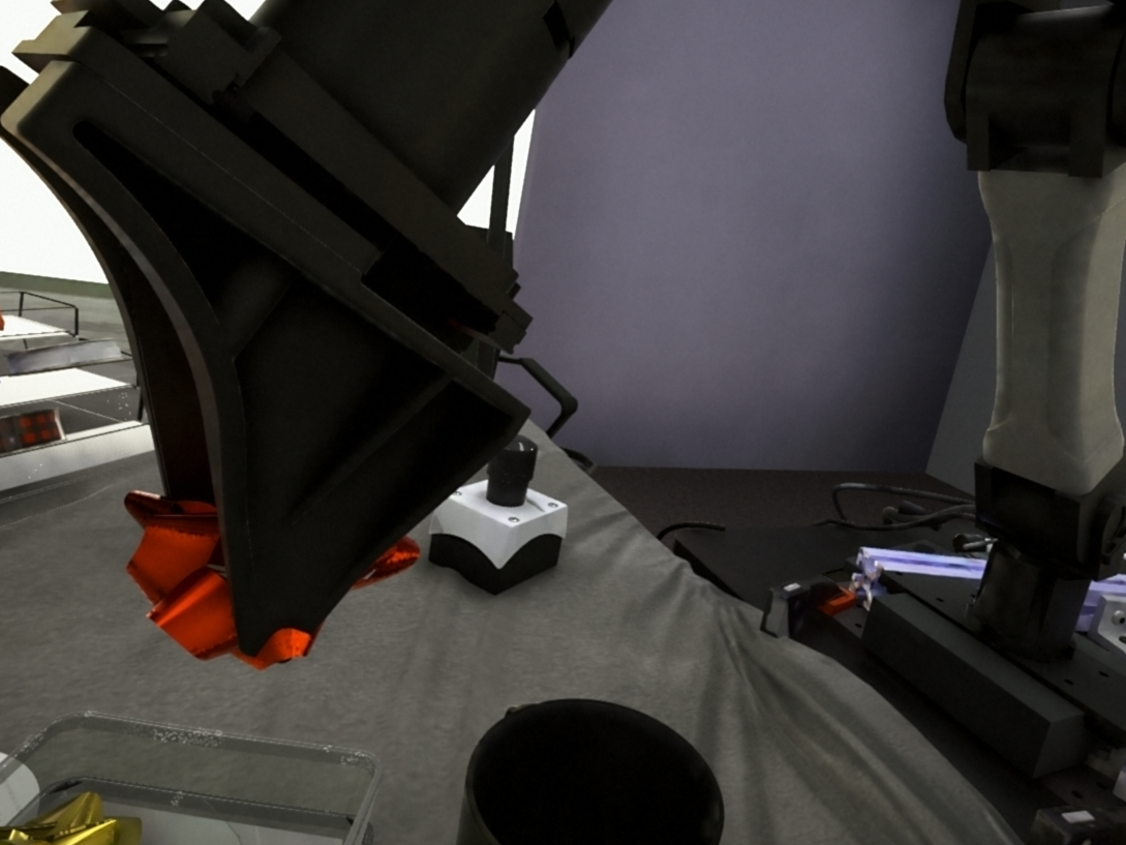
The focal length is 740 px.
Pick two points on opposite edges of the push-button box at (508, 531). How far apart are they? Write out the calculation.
Actual size ≈ 9.1 cm
Opposite edges: (467, 485), (544, 571)
Size in pixels = √((544 - 467)² + (571 - 485)²) = 115 px
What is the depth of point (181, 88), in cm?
11.0
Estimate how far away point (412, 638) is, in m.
0.46
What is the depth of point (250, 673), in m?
0.41
